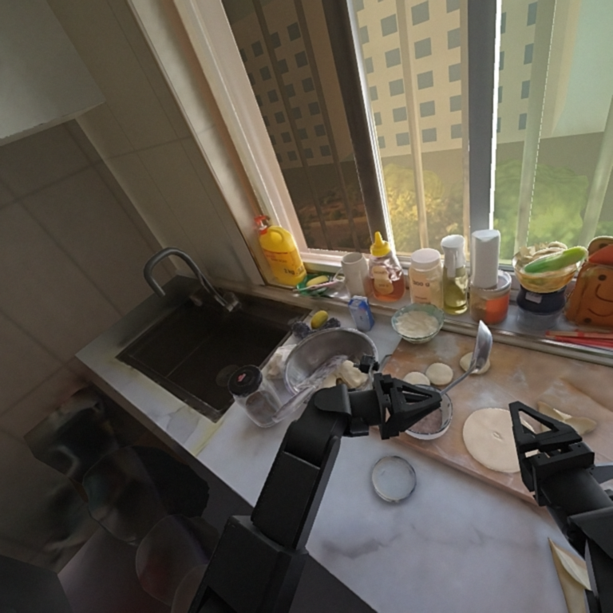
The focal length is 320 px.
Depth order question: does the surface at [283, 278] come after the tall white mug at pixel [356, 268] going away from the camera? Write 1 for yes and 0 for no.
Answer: 1
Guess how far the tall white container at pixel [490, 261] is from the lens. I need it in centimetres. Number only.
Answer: 70.3
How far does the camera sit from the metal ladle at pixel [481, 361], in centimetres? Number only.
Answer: 56.3
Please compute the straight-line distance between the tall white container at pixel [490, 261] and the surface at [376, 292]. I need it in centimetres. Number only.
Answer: 33.5
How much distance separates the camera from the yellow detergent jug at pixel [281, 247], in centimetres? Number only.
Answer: 108.7
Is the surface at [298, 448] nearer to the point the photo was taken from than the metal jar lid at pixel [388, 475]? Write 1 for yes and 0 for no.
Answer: 1
